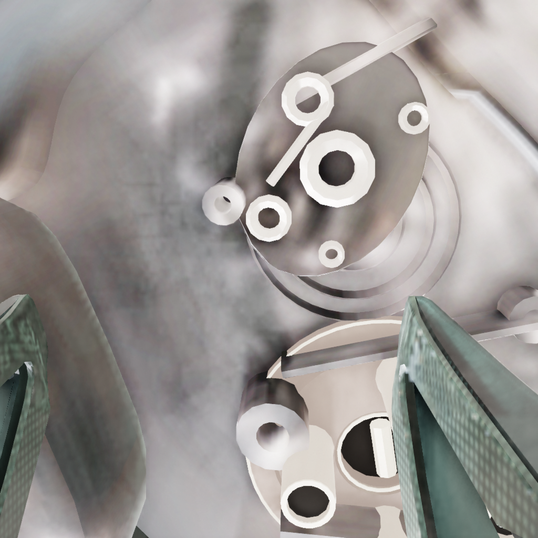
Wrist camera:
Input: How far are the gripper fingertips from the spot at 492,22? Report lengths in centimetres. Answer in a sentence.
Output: The separation between the fingertips and the spot at 492,22 measures 10.2 centimetres.
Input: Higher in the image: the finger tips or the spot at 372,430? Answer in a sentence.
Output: The finger tips are higher in the image.
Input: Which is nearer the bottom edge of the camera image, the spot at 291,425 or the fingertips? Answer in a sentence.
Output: The spot at 291,425 is nearer the bottom of the camera image than the fingertips.
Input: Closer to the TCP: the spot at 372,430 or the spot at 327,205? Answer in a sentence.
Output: Of the spot at 327,205 and the spot at 372,430, the fingertips are closer to the spot at 327,205.
